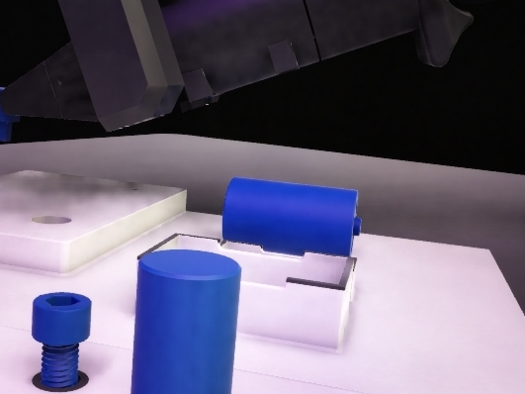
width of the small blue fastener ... 0.011 m
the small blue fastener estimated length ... 0.021 m
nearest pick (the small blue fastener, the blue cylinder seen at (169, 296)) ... the blue cylinder
